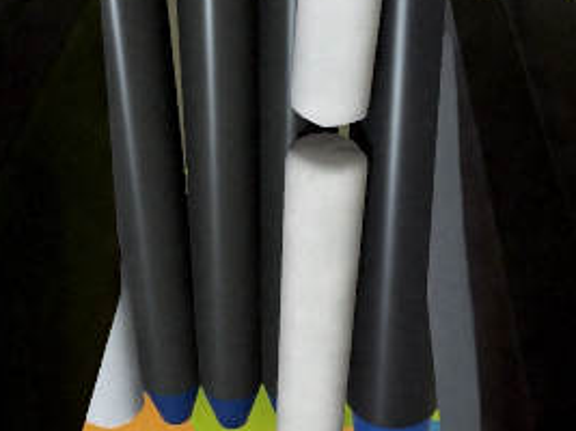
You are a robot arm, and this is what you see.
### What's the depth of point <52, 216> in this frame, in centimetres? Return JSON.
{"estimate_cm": 6.3}

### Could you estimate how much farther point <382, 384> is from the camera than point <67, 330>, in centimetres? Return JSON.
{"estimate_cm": 8.6}

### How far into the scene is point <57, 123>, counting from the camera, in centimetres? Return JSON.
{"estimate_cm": 6.4}

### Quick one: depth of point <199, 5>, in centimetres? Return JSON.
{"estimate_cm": 13.4}

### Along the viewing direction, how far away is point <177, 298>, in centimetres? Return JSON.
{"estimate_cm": 15.6}

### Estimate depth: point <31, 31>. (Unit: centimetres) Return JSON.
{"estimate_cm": 6.6}

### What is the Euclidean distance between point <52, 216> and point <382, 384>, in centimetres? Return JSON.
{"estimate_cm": 9.6}

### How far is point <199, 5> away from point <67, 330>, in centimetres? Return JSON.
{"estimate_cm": 7.2}

